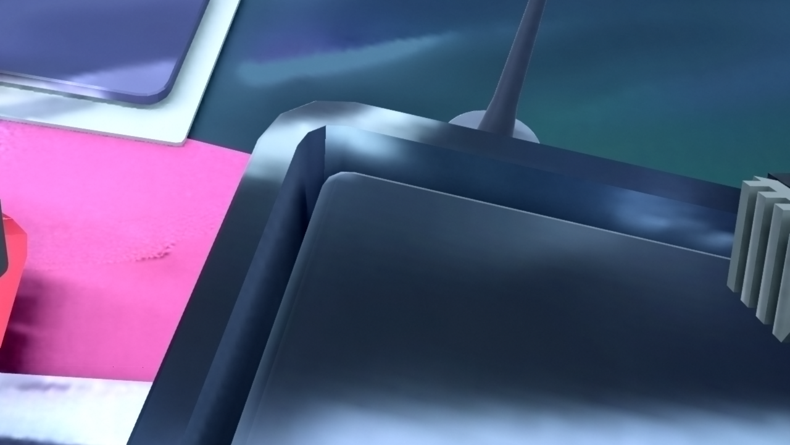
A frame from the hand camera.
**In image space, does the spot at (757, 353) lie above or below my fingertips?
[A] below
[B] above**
[A]

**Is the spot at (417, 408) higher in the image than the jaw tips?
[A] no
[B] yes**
[A]

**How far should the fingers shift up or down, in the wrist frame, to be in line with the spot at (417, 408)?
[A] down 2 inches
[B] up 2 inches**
[A]

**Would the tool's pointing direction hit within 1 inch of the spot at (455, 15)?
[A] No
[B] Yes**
[A]

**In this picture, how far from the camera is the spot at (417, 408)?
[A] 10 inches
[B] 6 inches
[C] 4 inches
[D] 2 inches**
[B]

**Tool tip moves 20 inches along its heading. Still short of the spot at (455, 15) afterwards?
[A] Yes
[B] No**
[B]

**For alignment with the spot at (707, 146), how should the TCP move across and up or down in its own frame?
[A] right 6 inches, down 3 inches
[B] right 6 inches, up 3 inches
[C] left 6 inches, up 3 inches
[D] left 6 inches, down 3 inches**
[A]

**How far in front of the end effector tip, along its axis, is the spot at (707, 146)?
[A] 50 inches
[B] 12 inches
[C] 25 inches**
[B]

